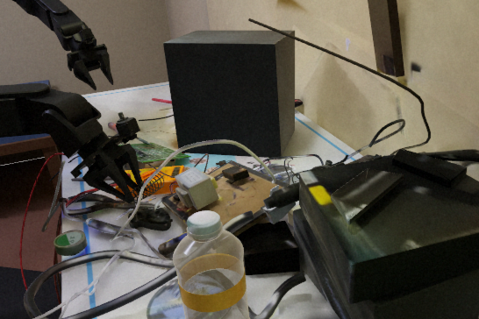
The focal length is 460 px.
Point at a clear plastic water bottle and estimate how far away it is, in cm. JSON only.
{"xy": [207, 256], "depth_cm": 46.1}
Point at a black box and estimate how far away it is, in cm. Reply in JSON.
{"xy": [461, 230], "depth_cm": 52.4}
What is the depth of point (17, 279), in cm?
157.3
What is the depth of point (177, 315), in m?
0.629
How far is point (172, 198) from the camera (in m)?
0.882
